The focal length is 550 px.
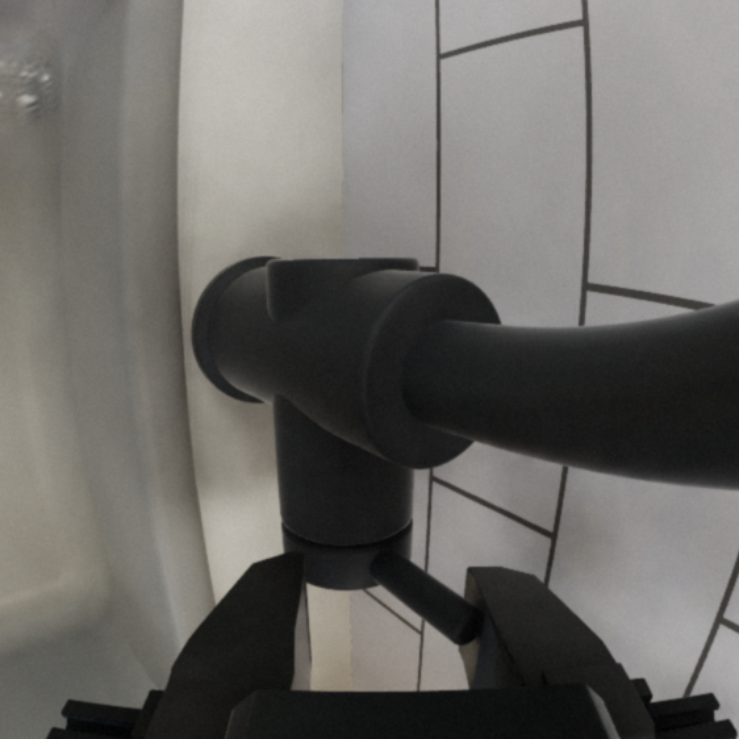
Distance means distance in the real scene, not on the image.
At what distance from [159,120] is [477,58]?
67 millimetres

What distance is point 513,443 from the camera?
0.066 m

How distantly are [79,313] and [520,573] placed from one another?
12.8cm

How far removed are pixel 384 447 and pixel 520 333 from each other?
0.091 ft

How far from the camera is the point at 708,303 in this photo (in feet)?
0.243

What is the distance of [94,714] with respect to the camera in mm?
61

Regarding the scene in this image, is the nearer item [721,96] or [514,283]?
[721,96]

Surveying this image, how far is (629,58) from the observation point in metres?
0.077

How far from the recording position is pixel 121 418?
0.125 metres

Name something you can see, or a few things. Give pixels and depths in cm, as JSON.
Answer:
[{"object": "tap lever", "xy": [375, 563], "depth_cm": 10.4}]

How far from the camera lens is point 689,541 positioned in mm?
79

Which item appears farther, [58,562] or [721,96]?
[58,562]

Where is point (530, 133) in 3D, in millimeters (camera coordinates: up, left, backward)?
(46, -30, -97)

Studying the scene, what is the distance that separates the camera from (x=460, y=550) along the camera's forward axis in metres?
0.127

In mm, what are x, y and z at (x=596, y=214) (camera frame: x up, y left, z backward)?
(28, -38, -88)

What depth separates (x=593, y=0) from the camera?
0.261ft

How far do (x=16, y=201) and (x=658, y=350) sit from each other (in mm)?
174
